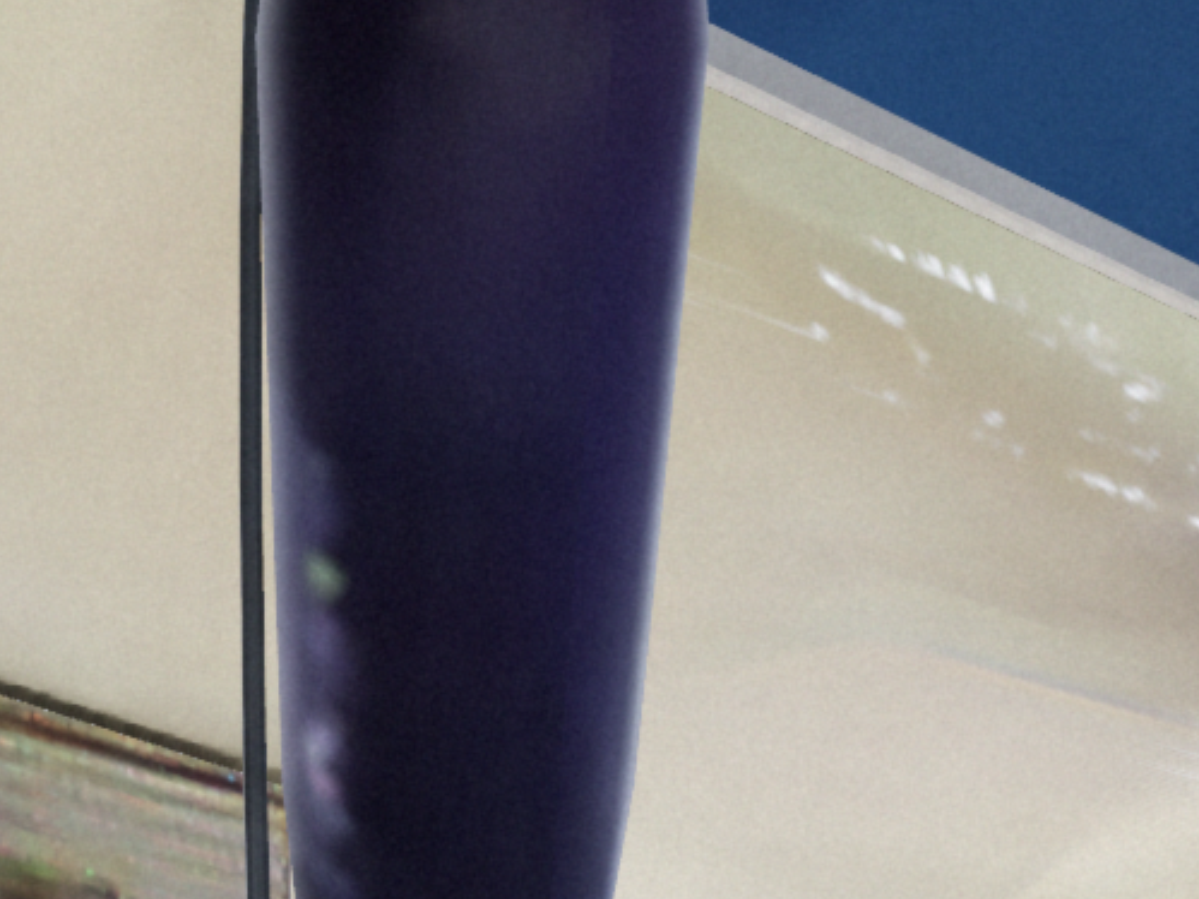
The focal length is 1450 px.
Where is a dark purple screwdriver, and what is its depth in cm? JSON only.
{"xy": [433, 30], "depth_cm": 6.1}
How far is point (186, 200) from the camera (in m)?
0.253
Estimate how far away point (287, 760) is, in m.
0.086
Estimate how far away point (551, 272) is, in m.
0.066
